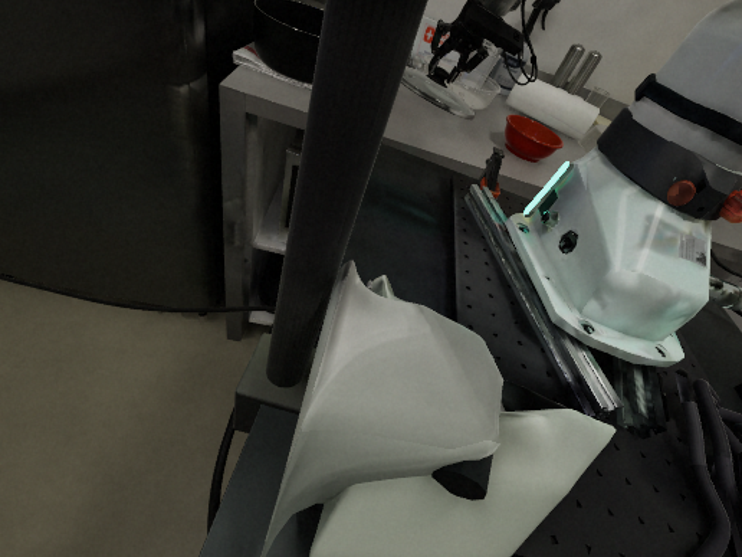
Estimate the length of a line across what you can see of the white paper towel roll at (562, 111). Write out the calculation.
Real span ≈ 27.9 cm
Opposite edges: (513, 87), (590, 125)
Span in the image = √((590 - 513)² + (125 - 87)²) = 86 px
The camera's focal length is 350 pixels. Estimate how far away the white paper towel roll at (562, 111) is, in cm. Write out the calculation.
Depth = focal length × real span / span in the image = 350 × 27.9 / 86 = 113.5 cm
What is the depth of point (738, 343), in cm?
47.8
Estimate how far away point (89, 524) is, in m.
0.880
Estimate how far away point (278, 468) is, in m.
0.208
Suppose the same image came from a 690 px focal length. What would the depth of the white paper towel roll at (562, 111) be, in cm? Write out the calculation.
Depth = focal length × real span / span in the image = 690 × 27.9 / 86 = 223.8 cm
